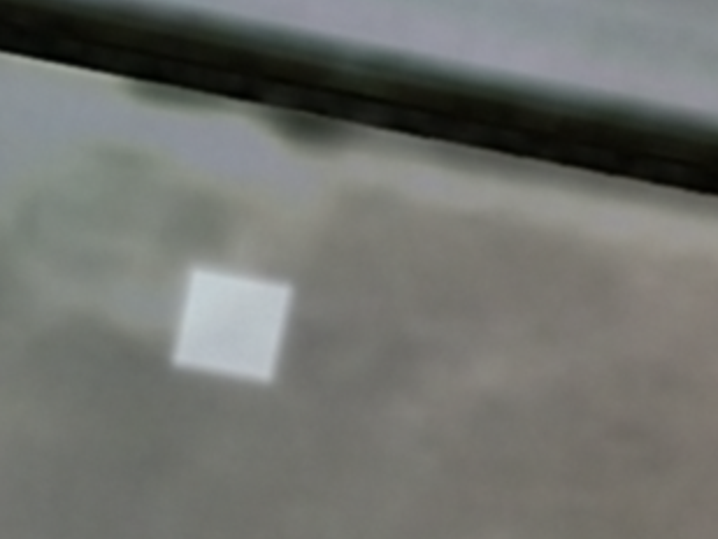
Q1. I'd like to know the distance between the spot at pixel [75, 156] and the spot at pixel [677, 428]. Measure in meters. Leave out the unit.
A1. 0.04

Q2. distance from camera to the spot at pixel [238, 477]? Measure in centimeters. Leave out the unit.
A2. 10

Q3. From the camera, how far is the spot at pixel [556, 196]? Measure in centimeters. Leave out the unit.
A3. 9

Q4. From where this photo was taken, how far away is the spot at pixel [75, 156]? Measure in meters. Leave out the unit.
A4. 0.09

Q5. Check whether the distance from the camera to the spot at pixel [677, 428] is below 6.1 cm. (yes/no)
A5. No.

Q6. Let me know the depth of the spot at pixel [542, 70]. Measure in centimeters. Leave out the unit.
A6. 9

